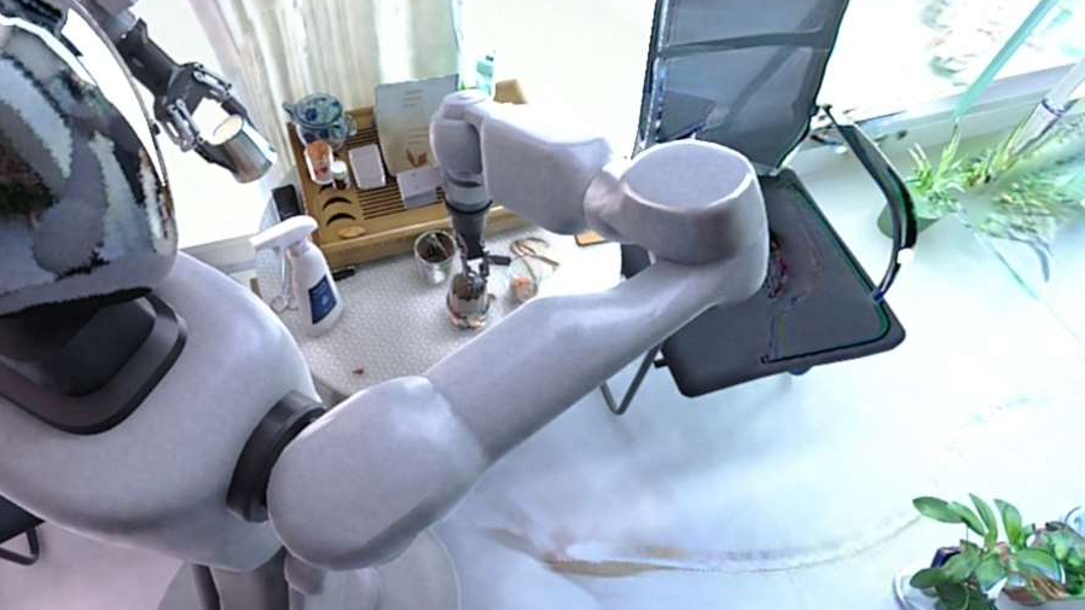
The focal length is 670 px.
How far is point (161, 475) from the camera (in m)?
0.431
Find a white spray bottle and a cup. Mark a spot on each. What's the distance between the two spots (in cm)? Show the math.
White spray bottle: at (328, 301), depth: about 109.2 cm
Cup: at (439, 250), depth: about 120.1 cm
Offset across the image: about 20.2 cm
Depth offset = 120.1 - 109.2 = 10.9 cm
Distance = sqrt(offset across the image^2 + depth offset^2) = sqrt(20.2^2 + 10.9^2) = 23.0 cm
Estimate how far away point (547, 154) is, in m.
0.627
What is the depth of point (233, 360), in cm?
46.7
